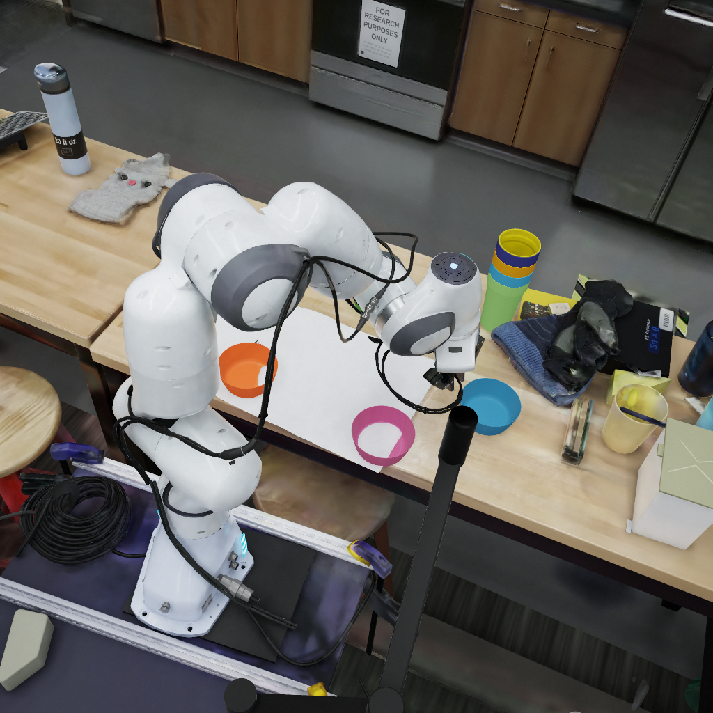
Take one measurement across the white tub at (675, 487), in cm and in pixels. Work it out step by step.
Real size ≈ 21.5 cm
Endpoints: (664, 543), (692, 424)
Apparent size = √((692 − 664)² + (543 − 424)²) = 122 px
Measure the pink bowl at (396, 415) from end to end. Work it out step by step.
Real size ≈ 12.0 cm
Endpoints: (360, 456), (403, 412)
Apparent size = √((403 − 360)² + (456 − 412)²) = 62 px
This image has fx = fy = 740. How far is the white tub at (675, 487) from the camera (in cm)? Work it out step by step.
Distance = focal length × real size / apparent size = 740 × 21.5 / 122 = 130.4 cm
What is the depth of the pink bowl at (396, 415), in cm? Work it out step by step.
Distance = focal length × real size / apparent size = 740 × 12.0 / 62 = 143.2 cm
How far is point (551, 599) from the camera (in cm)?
231.2
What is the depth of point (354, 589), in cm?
127.6
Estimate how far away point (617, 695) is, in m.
2.141
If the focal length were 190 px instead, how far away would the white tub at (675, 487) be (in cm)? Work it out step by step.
Distance = focal length × real size / apparent size = 190 × 21.5 / 122 = 33.5 cm
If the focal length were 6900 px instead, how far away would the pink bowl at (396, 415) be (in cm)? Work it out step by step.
Distance = focal length × real size / apparent size = 6900 × 12.0 / 62 = 1335.5 cm
